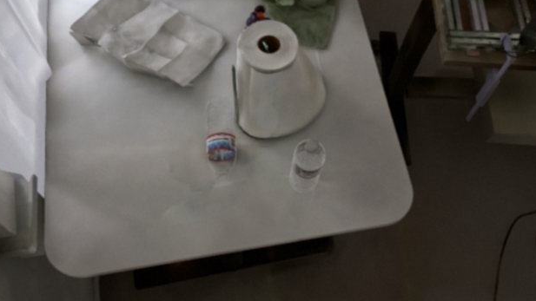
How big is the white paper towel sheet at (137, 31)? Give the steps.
Physical size ≈ 29.5 cm
Opposite edges: (94, 4), (201, 71)
Apparent size = √((201 − 94)² + (71 − 4)²) = 126 px
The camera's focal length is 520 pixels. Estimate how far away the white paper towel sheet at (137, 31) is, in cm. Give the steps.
Depth = focal length × physical size / apparent size = 520 × 29.5 / 126 = 121.7 cm
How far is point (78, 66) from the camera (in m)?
1.234
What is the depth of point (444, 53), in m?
1.387
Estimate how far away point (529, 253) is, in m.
1.969
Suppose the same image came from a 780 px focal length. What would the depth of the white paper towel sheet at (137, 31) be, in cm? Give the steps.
Depth = focal length × physical size / apparent size = 780 × 29.5 / 126 = 182.6 cm
